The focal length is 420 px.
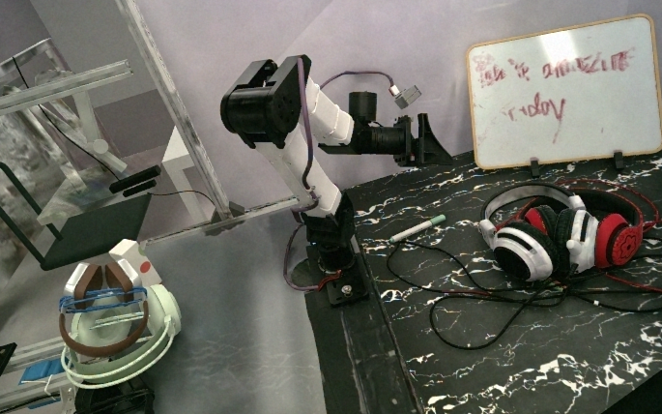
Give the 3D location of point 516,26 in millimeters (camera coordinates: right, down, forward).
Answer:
(414, -403, 958)

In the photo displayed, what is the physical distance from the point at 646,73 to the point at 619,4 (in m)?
0.214

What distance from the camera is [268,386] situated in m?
0.655

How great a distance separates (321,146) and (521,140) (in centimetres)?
44.6

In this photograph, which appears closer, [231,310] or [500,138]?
[231,310]

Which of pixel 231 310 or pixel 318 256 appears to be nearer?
pixel 231 310

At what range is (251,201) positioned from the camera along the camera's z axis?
1090mm

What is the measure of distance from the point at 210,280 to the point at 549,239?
63.9cm

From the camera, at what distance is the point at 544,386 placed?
22.10 inches

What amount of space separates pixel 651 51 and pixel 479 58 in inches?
12.45

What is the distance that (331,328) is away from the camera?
71.5 cm

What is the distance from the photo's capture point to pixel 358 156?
105.6 cm

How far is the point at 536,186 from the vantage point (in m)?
0.787

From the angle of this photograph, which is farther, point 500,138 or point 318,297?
point 500,138

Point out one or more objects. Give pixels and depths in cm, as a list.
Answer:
- brown headphones [89,283]: 67.3 cm
- headphone cable [547,285]: 67.9 cm
- whiteboard [564,115]: 89.3 cm
- pale green headphones [161,329]: 70.0 cm

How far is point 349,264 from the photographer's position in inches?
31.38

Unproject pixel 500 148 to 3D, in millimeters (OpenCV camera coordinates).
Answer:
(365, -127, 929)

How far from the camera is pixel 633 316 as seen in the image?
61.0 cm
